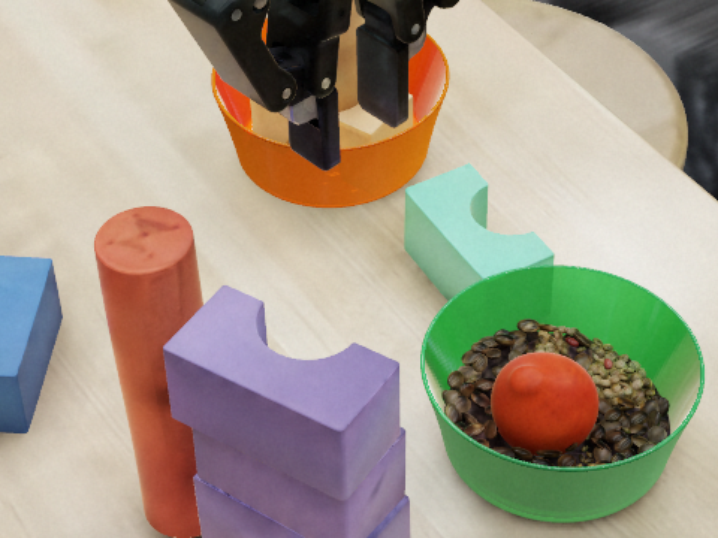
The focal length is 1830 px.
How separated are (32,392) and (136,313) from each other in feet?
0.51

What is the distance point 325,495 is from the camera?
0.65m

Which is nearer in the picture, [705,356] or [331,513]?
[331,513]

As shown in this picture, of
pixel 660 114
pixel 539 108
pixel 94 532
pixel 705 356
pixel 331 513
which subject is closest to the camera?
pixel 331 513

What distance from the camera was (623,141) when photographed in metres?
0.95

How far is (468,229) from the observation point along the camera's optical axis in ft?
2.78

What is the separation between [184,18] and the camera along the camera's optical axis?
1.987 ft

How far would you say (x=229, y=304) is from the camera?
0.66 metres

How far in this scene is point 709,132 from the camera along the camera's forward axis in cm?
251.5

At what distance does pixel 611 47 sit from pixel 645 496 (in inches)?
31.44

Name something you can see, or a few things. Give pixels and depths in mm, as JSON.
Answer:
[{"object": "green bowl", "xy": [642, 322], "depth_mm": 806}]

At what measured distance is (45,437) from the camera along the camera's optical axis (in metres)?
0.81

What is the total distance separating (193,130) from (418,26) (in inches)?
12.68

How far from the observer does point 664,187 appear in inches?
36.44

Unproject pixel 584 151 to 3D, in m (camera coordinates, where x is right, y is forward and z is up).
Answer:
(0.117, 0.947, 0.061)

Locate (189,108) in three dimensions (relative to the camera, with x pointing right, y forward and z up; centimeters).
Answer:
(-9.1, 98.1, 8.6)

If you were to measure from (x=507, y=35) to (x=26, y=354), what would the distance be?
1.180 ft

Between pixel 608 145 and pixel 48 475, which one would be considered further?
pixel 608 145
